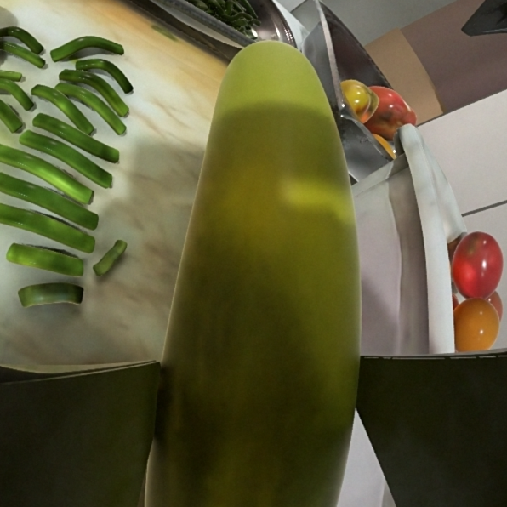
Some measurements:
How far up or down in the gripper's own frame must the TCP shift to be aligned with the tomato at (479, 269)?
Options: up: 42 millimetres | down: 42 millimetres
down: 42 millimetres
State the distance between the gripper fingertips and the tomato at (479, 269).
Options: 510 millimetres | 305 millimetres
305 millimetres
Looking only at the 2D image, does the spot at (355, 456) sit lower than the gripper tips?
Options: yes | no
yes
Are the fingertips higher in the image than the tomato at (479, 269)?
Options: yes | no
no
